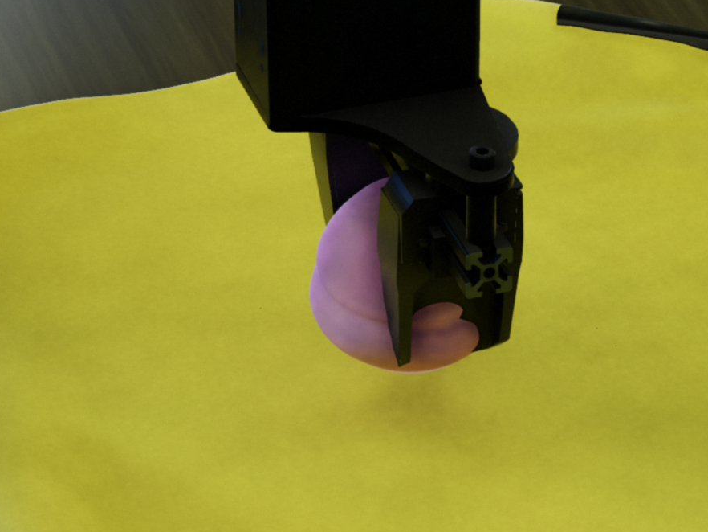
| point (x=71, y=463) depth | 28.7 inches |
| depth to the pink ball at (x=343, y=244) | 28.4 inches |
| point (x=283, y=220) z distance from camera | 32.0 inches |
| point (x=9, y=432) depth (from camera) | 29.0 inches |
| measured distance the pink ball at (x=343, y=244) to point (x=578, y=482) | 2.8 inches |
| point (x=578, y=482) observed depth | 28.5 inches |
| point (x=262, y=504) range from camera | 28.3 inches |
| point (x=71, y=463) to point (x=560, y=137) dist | 7.0 inches |
